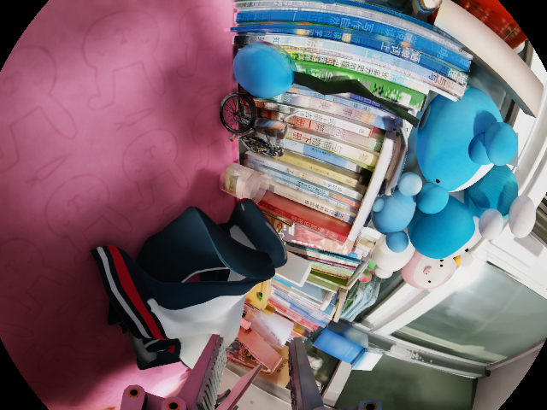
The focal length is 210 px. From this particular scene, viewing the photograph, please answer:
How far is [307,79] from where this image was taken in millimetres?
206

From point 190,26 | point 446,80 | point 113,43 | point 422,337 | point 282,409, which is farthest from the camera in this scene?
point 422,337

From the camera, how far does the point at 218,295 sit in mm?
273

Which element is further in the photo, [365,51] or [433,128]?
[433,128]

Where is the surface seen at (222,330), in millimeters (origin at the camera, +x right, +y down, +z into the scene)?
(-84, 206, 296)

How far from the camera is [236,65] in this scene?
19.1 centimetres

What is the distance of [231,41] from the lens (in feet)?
0.693

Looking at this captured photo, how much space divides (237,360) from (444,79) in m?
0.840

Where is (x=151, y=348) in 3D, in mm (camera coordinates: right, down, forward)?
(-185, 218, 227)

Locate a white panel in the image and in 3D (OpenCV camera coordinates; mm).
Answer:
[366,207], at (140, 4, 295)

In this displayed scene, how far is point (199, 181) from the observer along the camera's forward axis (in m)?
0.292

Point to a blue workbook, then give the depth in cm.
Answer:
(429, 52), 12.0 cm

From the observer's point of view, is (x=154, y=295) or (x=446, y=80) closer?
(x=446, y=80)

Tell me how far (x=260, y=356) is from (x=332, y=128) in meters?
0.648

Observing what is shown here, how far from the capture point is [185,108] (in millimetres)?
212

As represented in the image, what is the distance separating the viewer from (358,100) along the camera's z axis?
0.719 feet

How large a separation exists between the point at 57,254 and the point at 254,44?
0.986ft

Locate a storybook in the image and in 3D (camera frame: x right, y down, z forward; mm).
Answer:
(277, 164), at (7, -71, 361)

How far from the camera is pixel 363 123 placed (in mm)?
247

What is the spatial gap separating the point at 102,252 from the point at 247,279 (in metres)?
0.203
